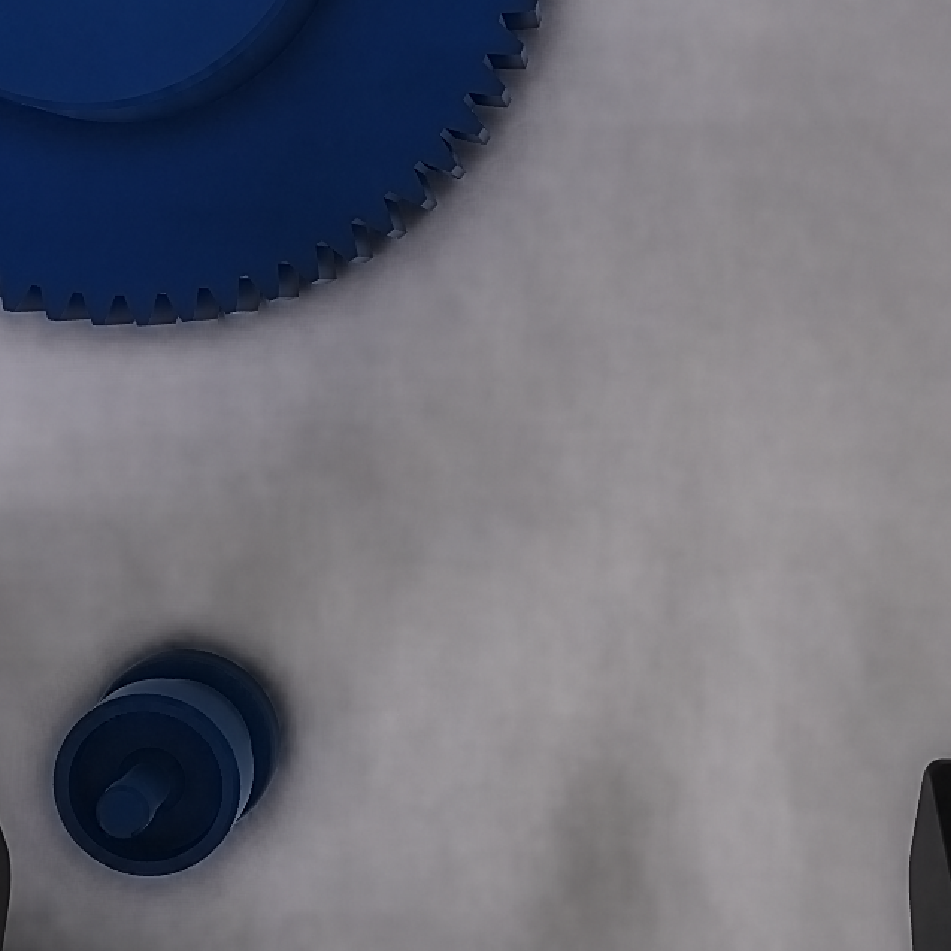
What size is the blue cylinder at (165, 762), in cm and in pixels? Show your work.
True span ≈ 1.9 cm
Opposite edges: (83, 849), (250, 674)
Span in pixels = √((250 - 83)² + (849 - 674)²) = 242 px
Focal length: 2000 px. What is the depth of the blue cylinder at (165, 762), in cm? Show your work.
Depth = focal length · true span / span in pixels = 2000 · 1.9 / 242 = 15.7 cm
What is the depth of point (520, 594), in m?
0.16
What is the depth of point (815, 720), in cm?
15.9
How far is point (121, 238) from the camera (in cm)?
14.5
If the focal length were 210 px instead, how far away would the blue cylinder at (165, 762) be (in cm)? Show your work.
Depth = focal length · true span / span in pixels = 210 · 1.9 / 242 = 1.6 cm
